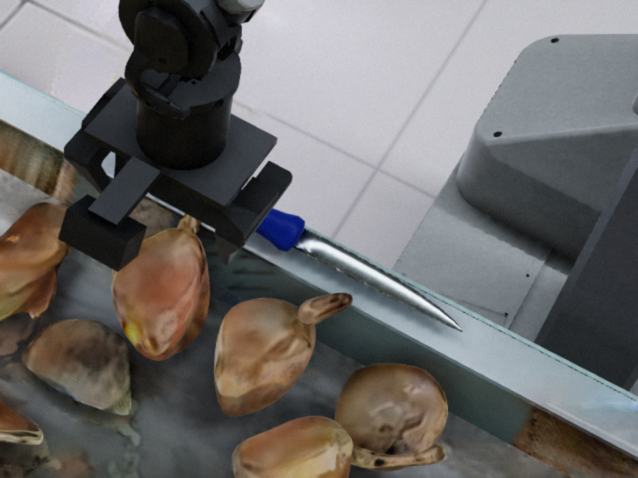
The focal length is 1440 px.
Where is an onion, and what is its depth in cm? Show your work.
Location: (253, 355)
Endpoints: (228, 312), (305, 366)
Span in pixels = √((305 − 228)² + (366 − 312)²) = 94 px
Real span ≈ 6.7 cm
Distance from the camera = focal length × real span / span in pixels = 1440 × 6.7 / 94 = 102.6 cm
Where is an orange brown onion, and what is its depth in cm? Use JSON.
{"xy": [275, 448], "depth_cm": 93.1}
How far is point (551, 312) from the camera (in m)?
1.631
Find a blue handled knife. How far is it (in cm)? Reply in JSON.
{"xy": [289, 237], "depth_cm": 102.7}
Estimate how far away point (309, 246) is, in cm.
103.4
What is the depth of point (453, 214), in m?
1.783
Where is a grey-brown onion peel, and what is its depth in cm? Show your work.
Location: (88, 378)
Endpoints: (42, 331), (130, 389)
Span in pixels = √((130 − 42)² + (389 − 331)²) = 105 px
Real span ≈ 7.8 cm
Distance from the camera = focal length × real span / span in pixels = 1440 × 7.8 / 105 = 107.0 cm
